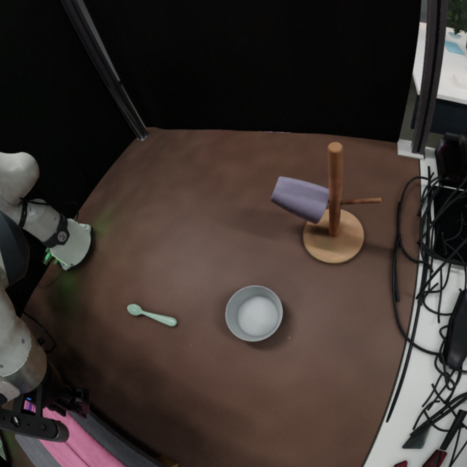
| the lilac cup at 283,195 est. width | 2.8 in |
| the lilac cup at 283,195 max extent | 4.2 in |
